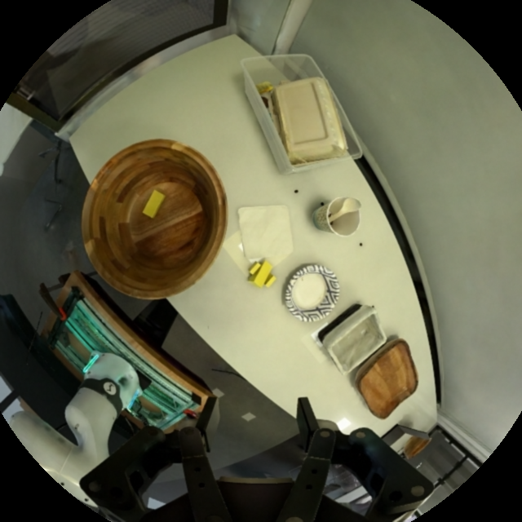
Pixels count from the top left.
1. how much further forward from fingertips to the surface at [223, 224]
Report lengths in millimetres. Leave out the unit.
214
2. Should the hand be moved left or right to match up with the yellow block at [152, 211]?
left
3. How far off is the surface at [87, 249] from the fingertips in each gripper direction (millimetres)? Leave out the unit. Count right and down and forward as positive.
[-337, -136, +174]
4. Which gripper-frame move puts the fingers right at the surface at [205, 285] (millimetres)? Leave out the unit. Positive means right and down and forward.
[-135, -65, +374]
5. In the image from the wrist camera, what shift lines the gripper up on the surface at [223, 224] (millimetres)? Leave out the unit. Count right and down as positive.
[-61, -179]
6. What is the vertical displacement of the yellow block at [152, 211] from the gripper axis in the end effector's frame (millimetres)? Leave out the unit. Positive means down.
-235
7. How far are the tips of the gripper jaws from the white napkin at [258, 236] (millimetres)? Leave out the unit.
416
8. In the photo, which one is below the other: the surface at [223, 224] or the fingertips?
the fingertips
